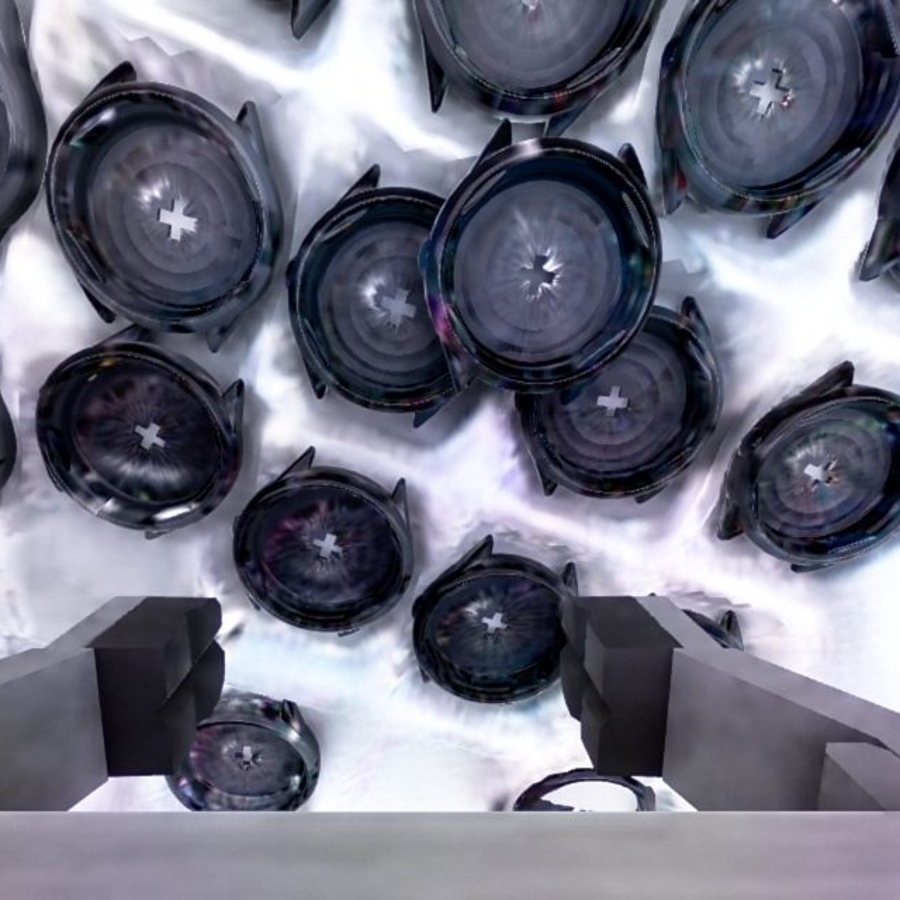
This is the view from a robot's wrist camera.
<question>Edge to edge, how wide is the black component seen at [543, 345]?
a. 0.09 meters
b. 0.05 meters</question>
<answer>b</answer>
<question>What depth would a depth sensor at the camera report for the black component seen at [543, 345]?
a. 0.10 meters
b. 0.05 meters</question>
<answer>a</answer>
